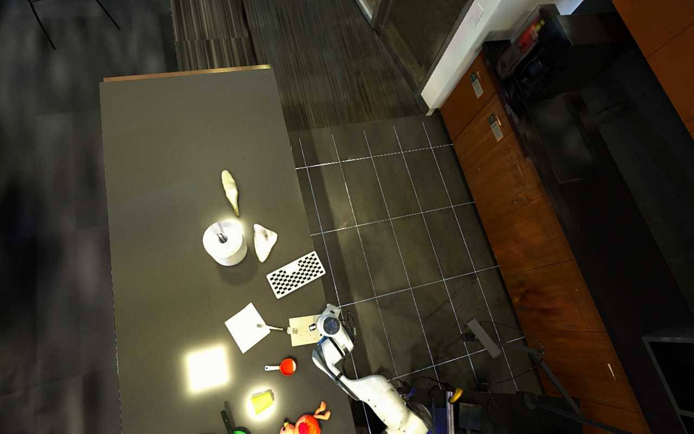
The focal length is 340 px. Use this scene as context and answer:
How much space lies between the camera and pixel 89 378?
2211 mm

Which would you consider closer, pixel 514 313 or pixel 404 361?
pixel 404 361

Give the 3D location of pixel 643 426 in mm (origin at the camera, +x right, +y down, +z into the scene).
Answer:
(1662, 1170, 1891)

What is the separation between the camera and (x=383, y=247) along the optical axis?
2.827 metres

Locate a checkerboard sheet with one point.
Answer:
(291, 280)

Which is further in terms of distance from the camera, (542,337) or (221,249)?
(542,337)

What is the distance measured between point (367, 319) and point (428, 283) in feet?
1.941

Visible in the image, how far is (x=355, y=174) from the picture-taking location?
299.3cm

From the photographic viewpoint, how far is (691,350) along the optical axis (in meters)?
1.717

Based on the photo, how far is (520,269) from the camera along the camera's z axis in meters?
2.605

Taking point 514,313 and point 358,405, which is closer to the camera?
point 358,405

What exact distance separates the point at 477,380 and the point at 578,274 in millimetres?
1131

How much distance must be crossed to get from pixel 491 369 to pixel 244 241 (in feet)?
7.309

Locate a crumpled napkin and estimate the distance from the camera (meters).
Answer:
[264, 245], 1.728 meters

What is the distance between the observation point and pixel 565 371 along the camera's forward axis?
2.368 m

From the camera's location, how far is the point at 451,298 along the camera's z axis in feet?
9.149

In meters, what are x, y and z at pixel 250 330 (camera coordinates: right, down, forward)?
(-0.464, 0.544, 1.618)

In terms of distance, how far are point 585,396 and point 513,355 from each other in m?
0.549

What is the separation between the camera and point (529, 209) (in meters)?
2.403
